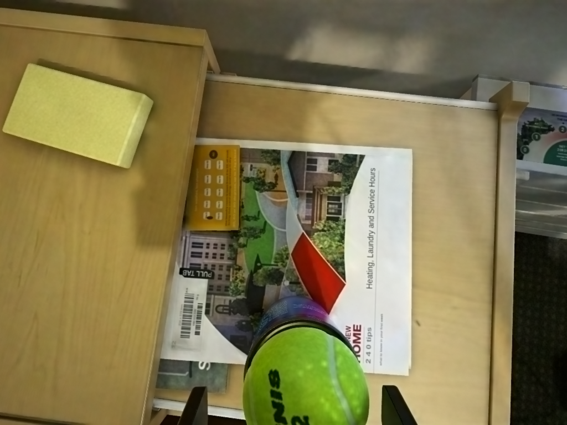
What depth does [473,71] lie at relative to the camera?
443mm

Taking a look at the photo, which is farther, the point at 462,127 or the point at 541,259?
the point at 541,259

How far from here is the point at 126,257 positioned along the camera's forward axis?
29.1 cm

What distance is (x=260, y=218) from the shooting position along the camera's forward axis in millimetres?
326

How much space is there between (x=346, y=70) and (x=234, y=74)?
0.642 feet

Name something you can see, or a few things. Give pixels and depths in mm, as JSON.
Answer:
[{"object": "pale yellow block", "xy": [86, 110], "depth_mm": 287}, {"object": "yellow card", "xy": [211, 164], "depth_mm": 329}]

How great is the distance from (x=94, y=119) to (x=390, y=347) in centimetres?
34.8

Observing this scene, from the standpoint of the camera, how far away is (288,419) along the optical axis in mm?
140

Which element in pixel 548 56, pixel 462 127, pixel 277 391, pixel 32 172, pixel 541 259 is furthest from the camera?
pixel 541 259

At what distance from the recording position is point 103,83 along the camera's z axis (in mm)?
291

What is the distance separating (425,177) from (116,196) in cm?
30.9

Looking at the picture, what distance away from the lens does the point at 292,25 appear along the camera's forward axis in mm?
414

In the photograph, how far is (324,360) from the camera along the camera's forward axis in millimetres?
153

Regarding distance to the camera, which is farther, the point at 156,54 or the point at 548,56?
the point at 548,56

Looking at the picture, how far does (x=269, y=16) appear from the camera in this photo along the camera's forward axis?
1.326ft

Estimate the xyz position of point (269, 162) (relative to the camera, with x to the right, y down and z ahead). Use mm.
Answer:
(-15, -53, 334)

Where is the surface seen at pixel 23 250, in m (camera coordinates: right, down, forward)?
(-0.239, 0.035, 0.292)

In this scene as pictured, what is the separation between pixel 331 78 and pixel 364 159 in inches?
9.58
